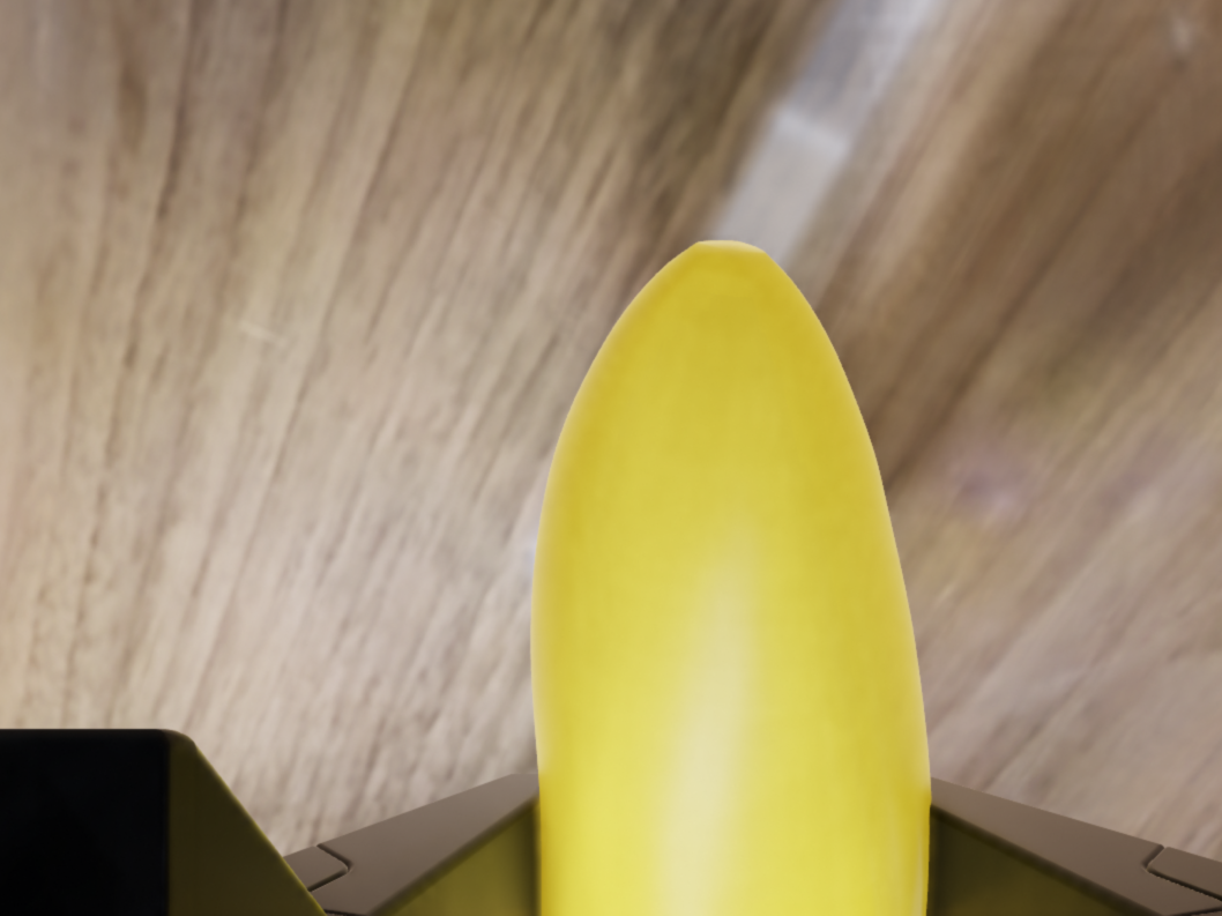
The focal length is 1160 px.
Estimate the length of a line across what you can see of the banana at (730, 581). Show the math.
Real size ≈ 2.7 cm
Edges: (532, 591), (902, 574)
Size in pixels = √((902 − 532)² + (591 − 574)²) = 370 px
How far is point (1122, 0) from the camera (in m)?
0.125
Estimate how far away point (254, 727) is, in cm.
17.5
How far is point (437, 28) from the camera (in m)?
0.133
